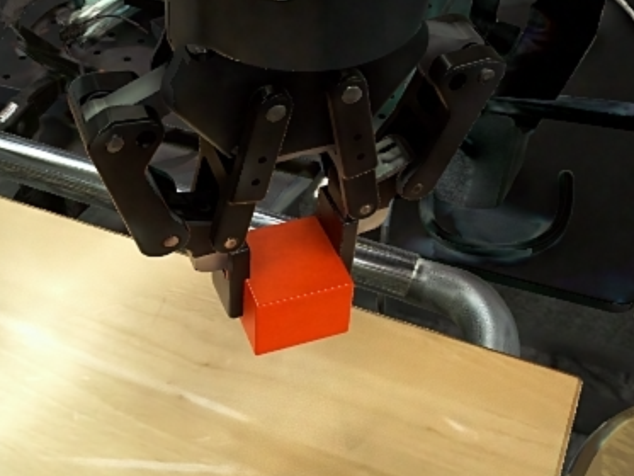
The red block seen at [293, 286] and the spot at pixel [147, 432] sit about 102 millimetres from each other.
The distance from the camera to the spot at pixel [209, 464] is 406 millimetres.
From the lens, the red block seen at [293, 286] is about 359 millimetres away.
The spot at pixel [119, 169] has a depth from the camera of 300 millimetres.
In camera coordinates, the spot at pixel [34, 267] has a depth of 472 millimetres.
